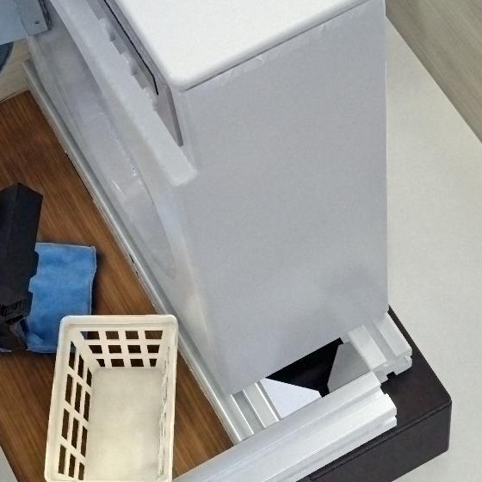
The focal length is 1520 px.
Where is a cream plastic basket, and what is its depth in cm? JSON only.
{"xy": [127, 429], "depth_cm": 128.0}
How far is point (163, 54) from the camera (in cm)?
87.7
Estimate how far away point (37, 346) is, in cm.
130.6
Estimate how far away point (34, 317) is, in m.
1.33
